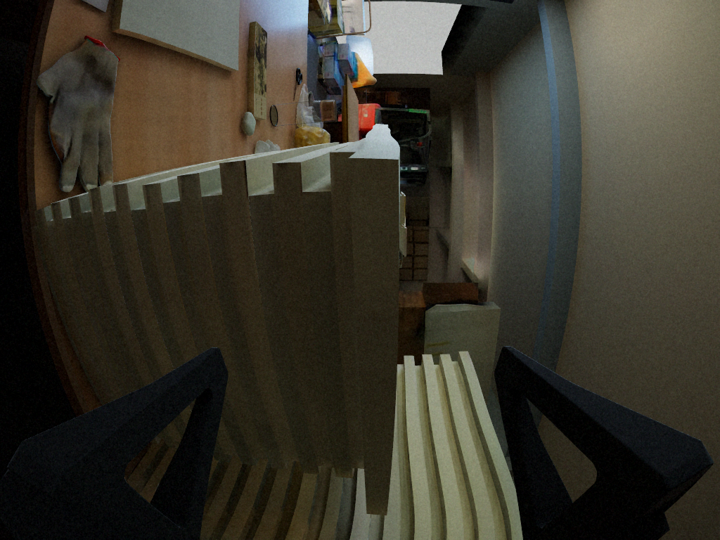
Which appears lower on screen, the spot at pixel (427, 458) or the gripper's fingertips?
the spot at pixel (427, 458)
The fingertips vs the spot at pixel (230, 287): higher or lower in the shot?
lower
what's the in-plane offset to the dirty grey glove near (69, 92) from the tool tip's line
left by 11.9 in and up by 5.6 in
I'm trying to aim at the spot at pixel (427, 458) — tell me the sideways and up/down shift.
right by 3.3 in and down by 11.8 in
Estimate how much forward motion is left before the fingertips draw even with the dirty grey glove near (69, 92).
7.5 in
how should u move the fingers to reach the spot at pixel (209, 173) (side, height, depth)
left by 3.7 in, up by 1.8 in and forward by 4.3 in
